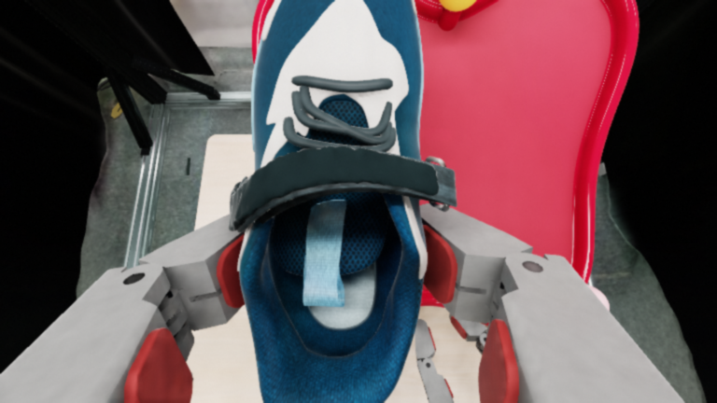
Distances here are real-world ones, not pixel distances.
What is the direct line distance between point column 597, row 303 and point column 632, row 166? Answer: Roughly 161.4 centimeters
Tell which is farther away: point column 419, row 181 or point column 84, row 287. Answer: Point column 84, row 287
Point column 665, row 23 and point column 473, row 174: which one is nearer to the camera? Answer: Point column 473, row 174
